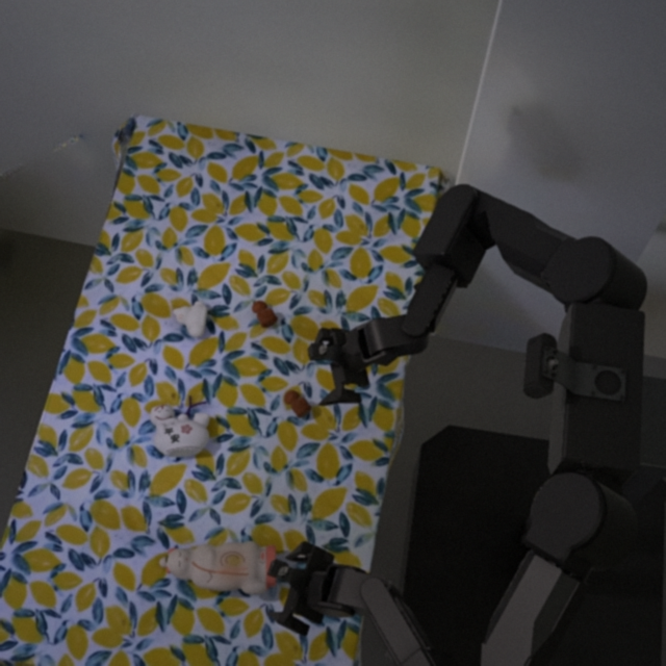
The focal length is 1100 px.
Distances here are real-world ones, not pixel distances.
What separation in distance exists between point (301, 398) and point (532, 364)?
2.310 ft

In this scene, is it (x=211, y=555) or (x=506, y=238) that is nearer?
(x=506, y=238)

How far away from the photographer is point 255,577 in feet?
6.705

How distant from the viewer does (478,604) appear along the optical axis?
8.426ft

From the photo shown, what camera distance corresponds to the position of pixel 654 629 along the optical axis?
2556 mm

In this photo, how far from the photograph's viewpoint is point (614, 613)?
2.568 meters

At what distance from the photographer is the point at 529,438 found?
8.996 ft

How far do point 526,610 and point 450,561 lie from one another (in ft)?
3.405

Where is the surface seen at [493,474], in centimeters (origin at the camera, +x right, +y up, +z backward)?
(39.4, -34.6, -270.1)

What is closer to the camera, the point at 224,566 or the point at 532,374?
the point at 532,374

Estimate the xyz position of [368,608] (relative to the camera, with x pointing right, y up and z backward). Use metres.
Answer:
(0.056, -0.430, -1.723)

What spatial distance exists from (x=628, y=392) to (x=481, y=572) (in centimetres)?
107.2

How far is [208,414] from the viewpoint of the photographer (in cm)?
219.9

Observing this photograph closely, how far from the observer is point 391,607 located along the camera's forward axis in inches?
67.30

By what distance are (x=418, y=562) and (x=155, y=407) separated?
796mm

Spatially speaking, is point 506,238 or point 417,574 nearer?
point 506,238

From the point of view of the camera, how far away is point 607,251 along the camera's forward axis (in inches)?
67.86
